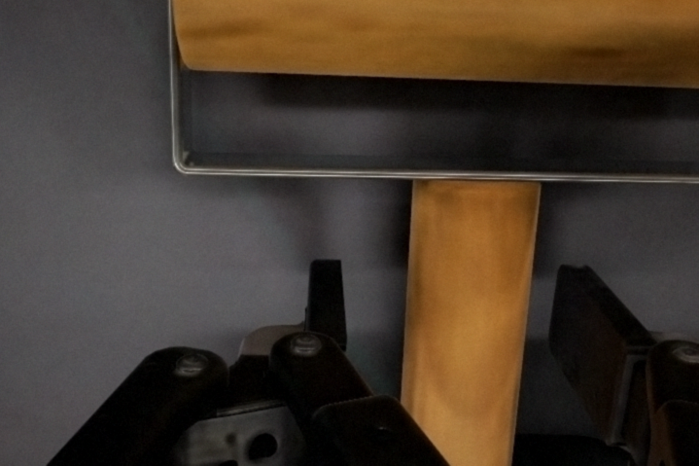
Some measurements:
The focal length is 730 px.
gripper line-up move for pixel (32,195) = left by 97 millimetres; up by 20 millimetres
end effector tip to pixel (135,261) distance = 75 millimetres
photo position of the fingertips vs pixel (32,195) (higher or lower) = lower
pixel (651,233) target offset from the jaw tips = right by 52 millimetres; up by 10 millimetres; forward by 12 millimetres
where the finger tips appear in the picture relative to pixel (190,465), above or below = above
